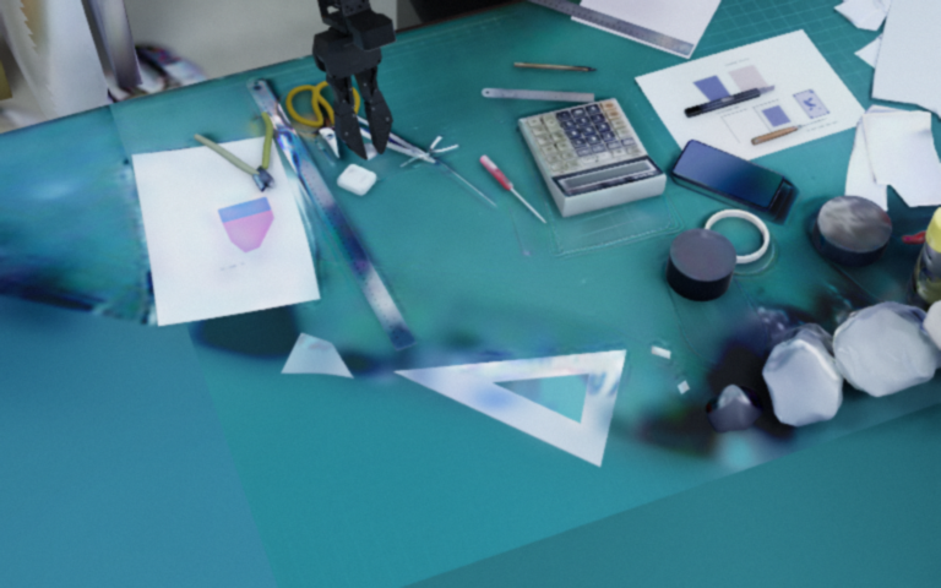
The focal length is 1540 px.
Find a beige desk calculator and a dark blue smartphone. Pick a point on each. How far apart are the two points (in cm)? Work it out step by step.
Beige desk calculator: pixel (588, 142), depth ≈ 227.2 cm
Dark blue smartphone: pixel (723, 181), depth ≈ 224.9 cm
Difference across the image ≈ 20.4 cm
Depth difference = 227.2 - 224.9 = 2.3 cm
Straight-line distance = √(difference across the image² + depth difference²) = √(20.4² + 2.3²) = 20.5 cm
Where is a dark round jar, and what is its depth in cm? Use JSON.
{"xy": [831, 249], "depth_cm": 216.2}
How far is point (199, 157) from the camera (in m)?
2.26
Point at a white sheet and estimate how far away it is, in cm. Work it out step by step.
Position in the image: (249, 260)
Opposite edges: (145, 240), (299, 216)
Size in the image = √((299 - 145)² + (240 - 216)²) = 156 px
Real size ≈ 21.8 cm
Distance from the camera = focal length · real size / size in the image = 1540 · 21.8 / 156 = 215.2 cm
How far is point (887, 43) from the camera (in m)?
2.44
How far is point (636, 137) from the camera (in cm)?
228.3
